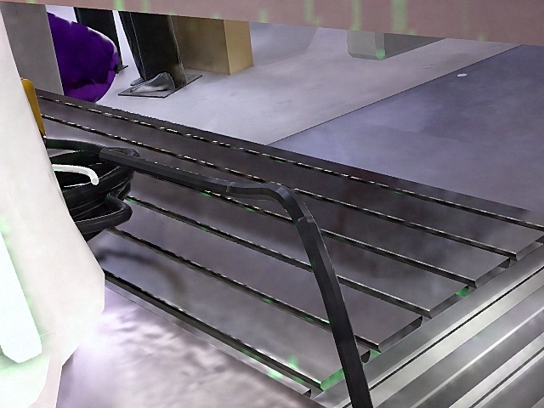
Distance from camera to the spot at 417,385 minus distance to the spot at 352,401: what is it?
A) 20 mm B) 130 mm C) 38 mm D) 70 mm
C

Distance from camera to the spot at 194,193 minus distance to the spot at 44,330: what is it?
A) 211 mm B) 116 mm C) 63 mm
A

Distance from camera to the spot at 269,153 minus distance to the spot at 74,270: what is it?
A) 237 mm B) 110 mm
A

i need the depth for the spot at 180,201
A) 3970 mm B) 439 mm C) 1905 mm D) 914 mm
B

